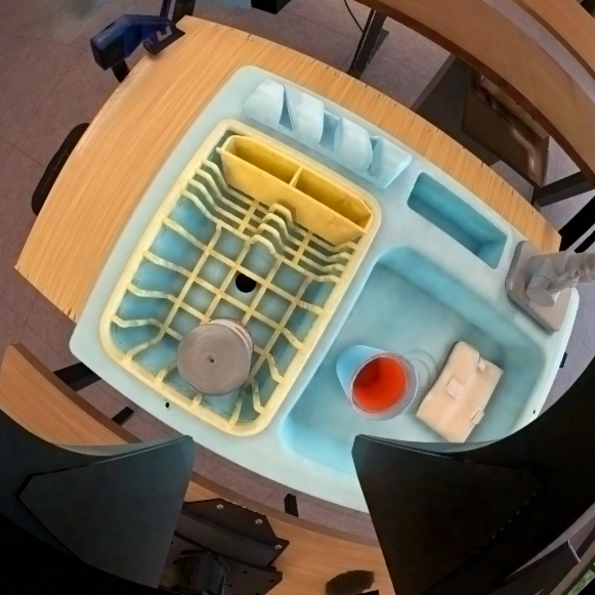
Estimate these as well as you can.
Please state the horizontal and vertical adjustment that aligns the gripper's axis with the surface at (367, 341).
82 millimetres right; 35 millimetres down
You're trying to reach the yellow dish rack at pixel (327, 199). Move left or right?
Right
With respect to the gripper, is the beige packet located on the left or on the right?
Right
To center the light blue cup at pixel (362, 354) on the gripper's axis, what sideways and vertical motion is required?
62 millimetres right; 17 millimetres down
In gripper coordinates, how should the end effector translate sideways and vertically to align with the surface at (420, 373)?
138 millimetres right; 68 millimetres down
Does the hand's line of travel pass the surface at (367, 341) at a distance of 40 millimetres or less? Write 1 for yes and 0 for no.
0
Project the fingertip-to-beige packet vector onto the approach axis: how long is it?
106 millimetres
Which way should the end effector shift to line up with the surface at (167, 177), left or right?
Left
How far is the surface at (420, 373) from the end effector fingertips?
201 millimetres
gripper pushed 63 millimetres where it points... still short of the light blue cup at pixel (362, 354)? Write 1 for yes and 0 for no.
1
